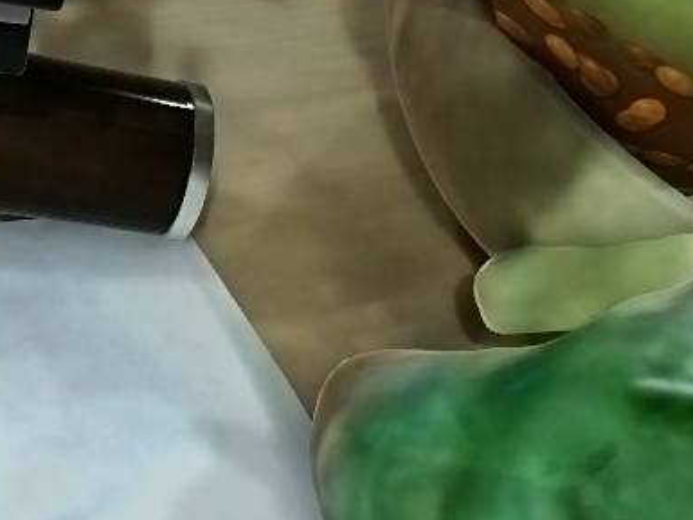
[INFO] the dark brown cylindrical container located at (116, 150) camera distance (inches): 17.2
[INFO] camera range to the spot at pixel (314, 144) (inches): 21.7
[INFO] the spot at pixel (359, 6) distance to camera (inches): 24.4
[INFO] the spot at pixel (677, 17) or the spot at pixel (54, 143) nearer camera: spot at pixel (677, 17)
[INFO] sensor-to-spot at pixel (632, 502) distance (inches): 14.7
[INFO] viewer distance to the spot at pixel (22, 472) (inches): 16.0
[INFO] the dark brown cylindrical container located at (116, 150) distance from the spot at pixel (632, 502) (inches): 7.9
